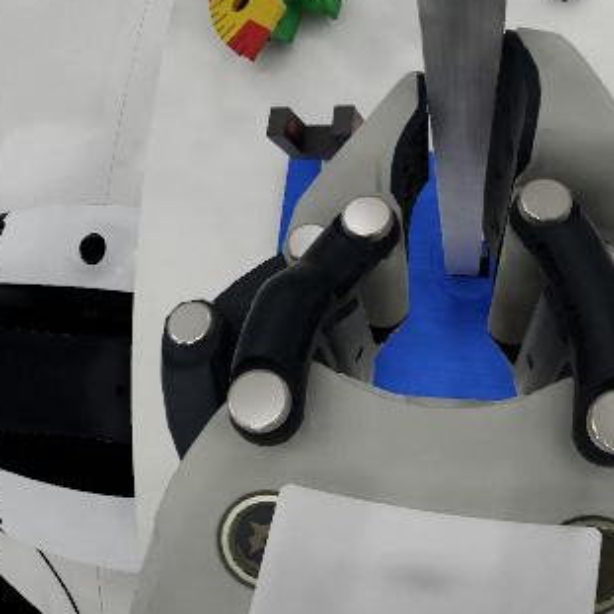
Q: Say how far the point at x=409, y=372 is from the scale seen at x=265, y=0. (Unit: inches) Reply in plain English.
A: The vector from the point at x=409, y=372 to the scale seen at x=265, y=0 has a length of 9.3in.
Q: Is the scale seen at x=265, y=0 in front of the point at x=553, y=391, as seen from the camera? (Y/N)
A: N
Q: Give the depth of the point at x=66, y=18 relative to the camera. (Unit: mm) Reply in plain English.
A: The point at x=66, y=18 appears at a camera distance of 1491mm.
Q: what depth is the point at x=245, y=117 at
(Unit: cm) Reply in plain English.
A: Seen from the camera, the point at x=245, y=117 lies at a depth of 35.0cm.
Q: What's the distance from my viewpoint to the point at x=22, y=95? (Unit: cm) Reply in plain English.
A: From where the picture was taken, the point at x=22, y=95 is about 151.0cm away.
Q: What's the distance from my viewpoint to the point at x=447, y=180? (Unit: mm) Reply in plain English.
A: From where the picture was taken, the point at x=447, y=180 is about 141mm away.
